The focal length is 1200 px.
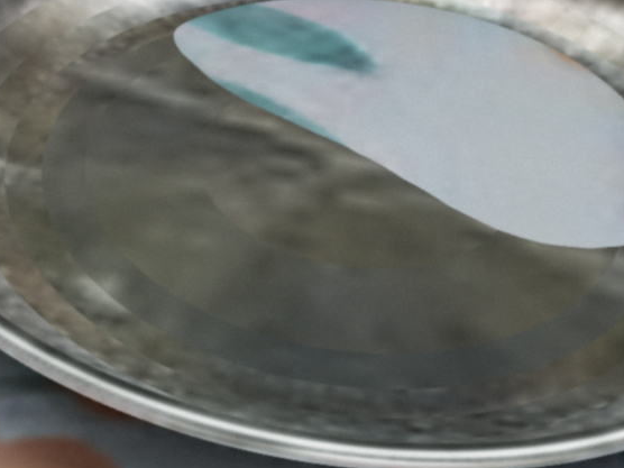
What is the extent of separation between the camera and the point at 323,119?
0.187 m

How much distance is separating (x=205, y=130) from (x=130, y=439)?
61mm

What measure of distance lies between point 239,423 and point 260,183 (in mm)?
60

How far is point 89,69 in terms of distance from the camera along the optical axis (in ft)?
0.632

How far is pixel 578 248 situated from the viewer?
0.167 metres

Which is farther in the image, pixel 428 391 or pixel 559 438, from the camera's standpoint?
pixel 428 391

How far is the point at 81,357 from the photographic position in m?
0.138

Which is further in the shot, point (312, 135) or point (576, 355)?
point (312, 135)

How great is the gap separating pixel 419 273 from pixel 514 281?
0.013 meters

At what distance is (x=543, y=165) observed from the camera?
182 millimetres

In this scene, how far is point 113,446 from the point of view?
13.4 cm

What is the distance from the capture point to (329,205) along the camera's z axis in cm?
17.0

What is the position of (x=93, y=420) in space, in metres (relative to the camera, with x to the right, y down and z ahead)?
(-0.025, 0.021, 0.137)

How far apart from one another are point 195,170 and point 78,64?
0.110ft

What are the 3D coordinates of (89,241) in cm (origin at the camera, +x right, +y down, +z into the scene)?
(-3.0, 0.1, 16.0)

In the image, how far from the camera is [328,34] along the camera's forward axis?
0.679ft
